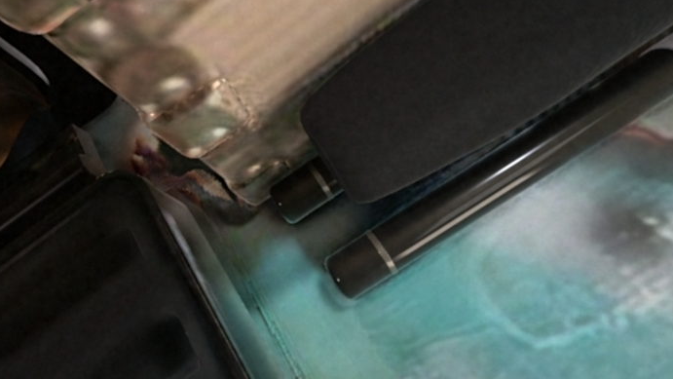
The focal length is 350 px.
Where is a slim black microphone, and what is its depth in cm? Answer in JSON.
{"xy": [433, 212], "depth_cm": 13.9}
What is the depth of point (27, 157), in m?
0.153
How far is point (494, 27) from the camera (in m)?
0.100
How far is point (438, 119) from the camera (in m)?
0.104
